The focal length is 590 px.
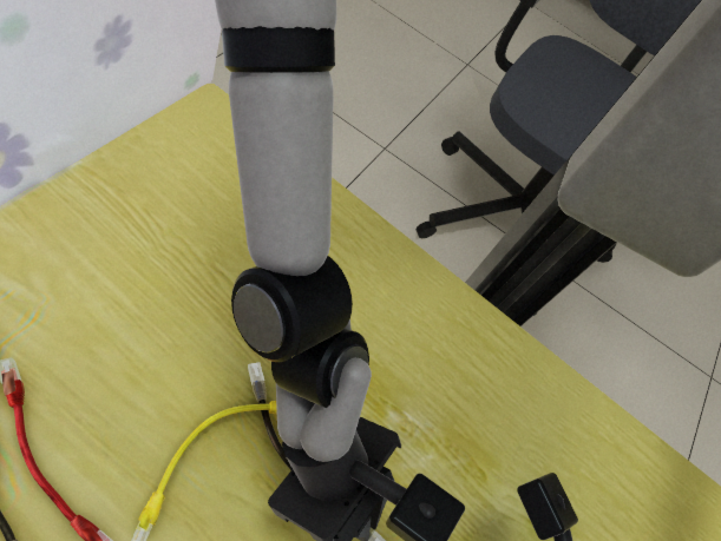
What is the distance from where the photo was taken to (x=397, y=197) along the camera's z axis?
1.768 m

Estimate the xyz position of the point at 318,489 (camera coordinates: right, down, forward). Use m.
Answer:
(-0.032, 0.166, 0.445)

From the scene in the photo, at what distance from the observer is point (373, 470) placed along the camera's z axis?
438mm

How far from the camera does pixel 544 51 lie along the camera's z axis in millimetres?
1508

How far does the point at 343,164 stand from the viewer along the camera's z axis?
1.779 metres

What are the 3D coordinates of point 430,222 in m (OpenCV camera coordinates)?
(0.198, -0.138, 1.673)

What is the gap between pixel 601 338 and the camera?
169.8 centimetres

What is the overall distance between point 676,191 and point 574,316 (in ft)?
4.104

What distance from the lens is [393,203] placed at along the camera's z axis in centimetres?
175.2

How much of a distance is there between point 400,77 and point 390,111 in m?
0.184

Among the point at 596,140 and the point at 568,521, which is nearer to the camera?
the point at 568,521

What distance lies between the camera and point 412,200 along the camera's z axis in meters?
1.777

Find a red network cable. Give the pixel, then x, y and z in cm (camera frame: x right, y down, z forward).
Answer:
(28,455), at (-28.8, 16.1, 51.3)

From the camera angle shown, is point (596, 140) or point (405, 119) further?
point (405, 119)

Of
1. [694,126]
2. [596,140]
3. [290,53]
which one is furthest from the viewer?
[596,140]

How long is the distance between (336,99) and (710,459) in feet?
4.986

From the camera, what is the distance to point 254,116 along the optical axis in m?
0.327

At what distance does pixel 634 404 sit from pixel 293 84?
1.586 meters

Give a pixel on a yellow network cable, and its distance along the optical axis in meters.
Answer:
(198, 428), 0.554 meters
